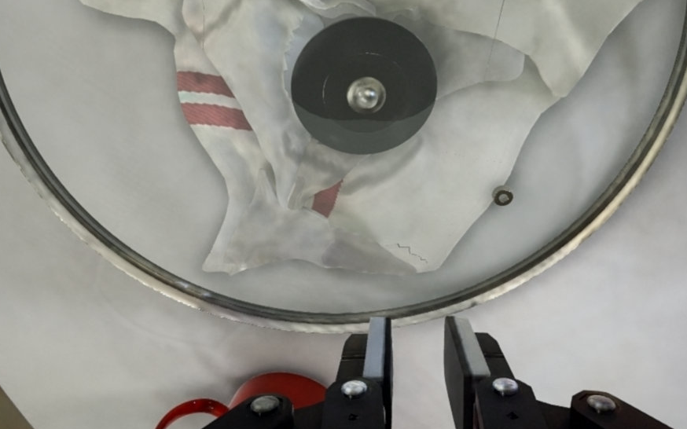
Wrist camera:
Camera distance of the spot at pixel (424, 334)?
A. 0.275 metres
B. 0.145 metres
A
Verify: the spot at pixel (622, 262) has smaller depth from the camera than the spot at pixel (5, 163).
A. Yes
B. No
A
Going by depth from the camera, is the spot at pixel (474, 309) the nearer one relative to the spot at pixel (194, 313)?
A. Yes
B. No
A
